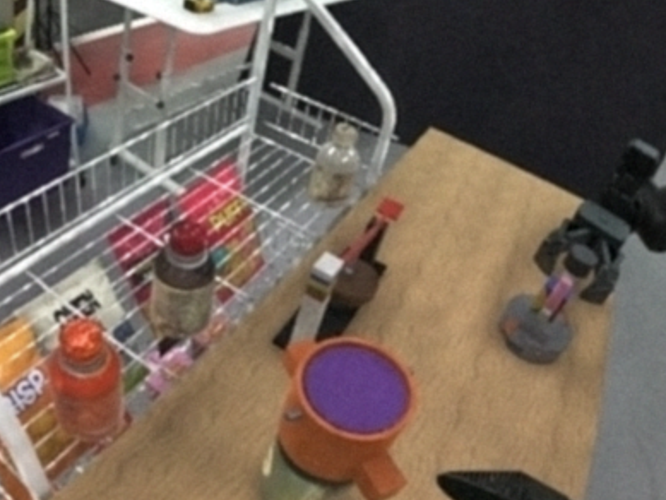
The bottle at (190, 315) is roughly 2.5 in across.
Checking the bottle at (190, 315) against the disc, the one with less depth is the disc.
